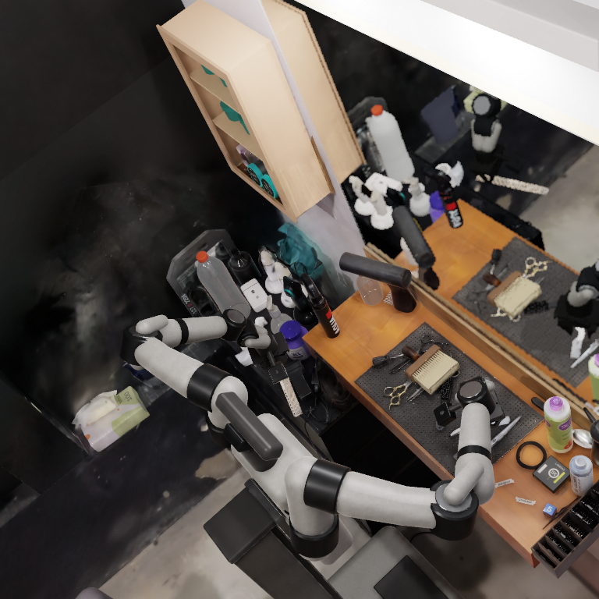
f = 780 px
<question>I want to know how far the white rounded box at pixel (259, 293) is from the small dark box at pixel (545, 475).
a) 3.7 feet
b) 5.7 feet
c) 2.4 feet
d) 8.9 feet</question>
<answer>a)</answer>
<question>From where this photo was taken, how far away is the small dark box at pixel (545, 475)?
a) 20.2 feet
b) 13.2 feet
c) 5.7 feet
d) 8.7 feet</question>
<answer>c)</answer>
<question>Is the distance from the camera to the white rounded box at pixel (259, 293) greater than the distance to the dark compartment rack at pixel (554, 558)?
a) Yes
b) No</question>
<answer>a)</answer>
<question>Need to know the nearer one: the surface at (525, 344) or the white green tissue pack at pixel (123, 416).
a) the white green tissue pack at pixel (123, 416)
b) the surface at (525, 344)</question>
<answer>b)</answer>
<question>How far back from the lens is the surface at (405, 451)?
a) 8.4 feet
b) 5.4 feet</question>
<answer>a)</answer>
